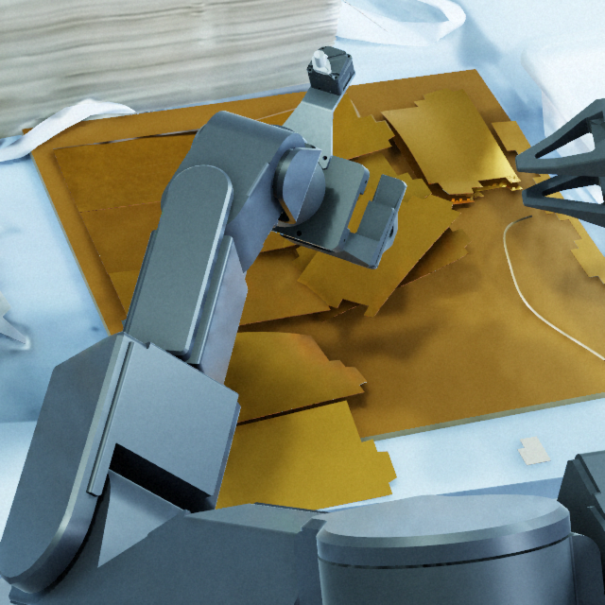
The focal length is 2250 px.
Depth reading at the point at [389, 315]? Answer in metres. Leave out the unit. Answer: 1.76
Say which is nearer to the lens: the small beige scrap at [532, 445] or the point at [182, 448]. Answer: point at [182, 448]
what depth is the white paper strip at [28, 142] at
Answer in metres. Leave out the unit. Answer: 1.86
